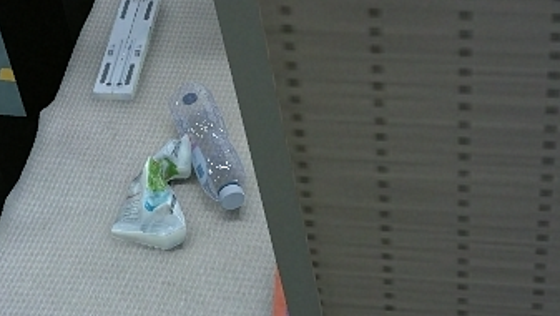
How much more distant from the viewpoint is the point at [60, 50] than the point at [68, 80]? 41 cm
please estimate depth for the clear plastic bottle at [188, 105] 207 cm
How much distance separates the camera from the white folded laptop stand at [137, 39]? 225 cm
Let me know the depth of the point at [50, 250]. 199 cm
Quick check: how far is the white folded laptop stand at [137, 39] from the clear plastic bottle at [188, 105]? 23 cm
Estimate the camera's range to the point at [65, 238]. 200 cm
